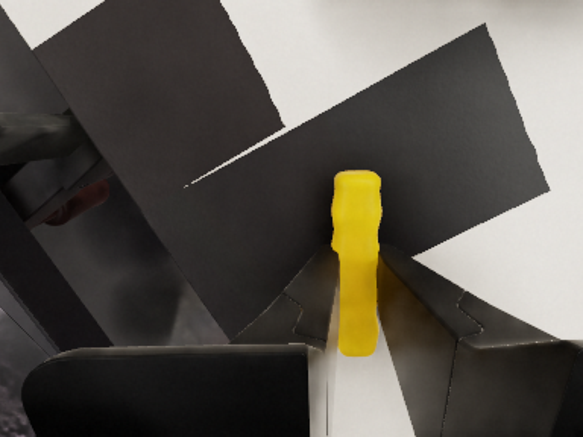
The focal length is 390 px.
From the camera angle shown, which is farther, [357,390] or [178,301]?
[178,301]

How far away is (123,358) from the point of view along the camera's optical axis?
3.7 cm

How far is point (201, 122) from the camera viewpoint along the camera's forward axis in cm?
10.9

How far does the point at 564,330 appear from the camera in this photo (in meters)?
0.12

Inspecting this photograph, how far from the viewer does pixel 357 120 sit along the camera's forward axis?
107 millimetres

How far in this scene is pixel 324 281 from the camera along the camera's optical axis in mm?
82

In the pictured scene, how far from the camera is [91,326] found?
13.2 cm

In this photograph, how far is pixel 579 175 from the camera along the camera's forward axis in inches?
4.24

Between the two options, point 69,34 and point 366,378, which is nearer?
point 69,34

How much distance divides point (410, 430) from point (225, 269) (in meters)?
0.08

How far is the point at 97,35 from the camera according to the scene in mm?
104

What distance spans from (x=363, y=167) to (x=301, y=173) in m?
0.02

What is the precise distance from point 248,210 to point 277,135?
0.91 inches

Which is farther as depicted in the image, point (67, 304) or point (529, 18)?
point (67, 304)

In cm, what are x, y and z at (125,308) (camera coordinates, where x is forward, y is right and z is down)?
(95.2, -39.6, 21.6)

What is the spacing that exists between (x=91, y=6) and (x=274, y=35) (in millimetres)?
47

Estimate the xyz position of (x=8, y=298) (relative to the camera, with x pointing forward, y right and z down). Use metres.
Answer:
(0.112, -0.079, 0.022)
